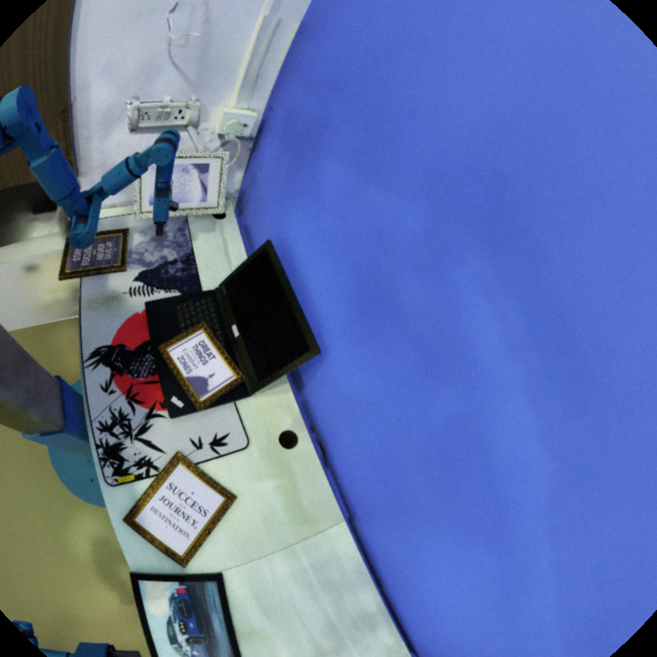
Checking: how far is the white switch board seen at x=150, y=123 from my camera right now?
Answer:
~659 millimetres
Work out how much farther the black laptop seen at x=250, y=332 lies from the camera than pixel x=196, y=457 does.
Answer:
~132 millimetres
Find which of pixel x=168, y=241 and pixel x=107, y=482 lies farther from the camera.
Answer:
pixel x=168, y=241
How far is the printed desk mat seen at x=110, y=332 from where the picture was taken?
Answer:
~680 millimetres
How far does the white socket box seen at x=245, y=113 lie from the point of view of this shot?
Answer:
~758 millimetres
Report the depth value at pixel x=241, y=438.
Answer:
~714 millimetres
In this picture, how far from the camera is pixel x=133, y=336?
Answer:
~707 millimetres
